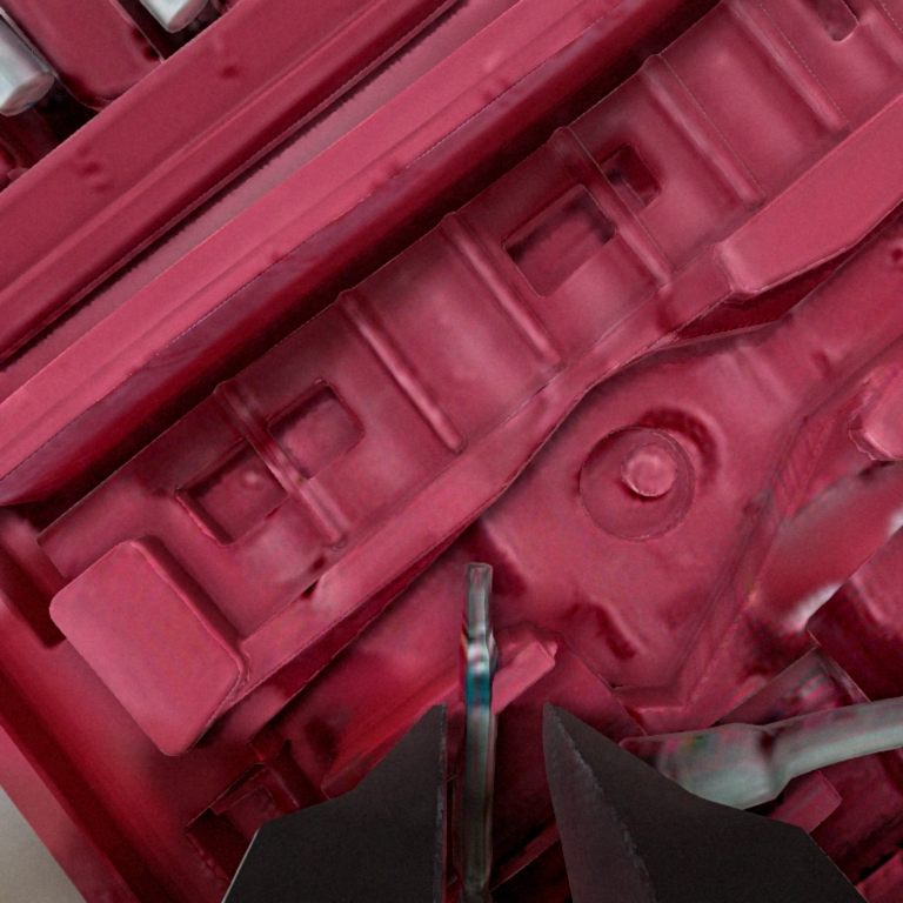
How far are you from the spot at <592, 530>? Measure from the fingertips. Roughly 1.2 in
So if I just push forward from here, do I pass within 1 in of the spot at <782, 328>? No
How big is the sideways gap from the hand to the spot at <504, 607>, and which way? Right by 0.1 in
depth of the spot at <504, 607> Roughly 3.5 in
Give the depth of the spot at <782, 328> relative to the camera. Roughly 3.5 in
Quick one: in the hand's frame, is the spot at <504, 607> up or down from the tool line, and how far? Up by 0.4 in
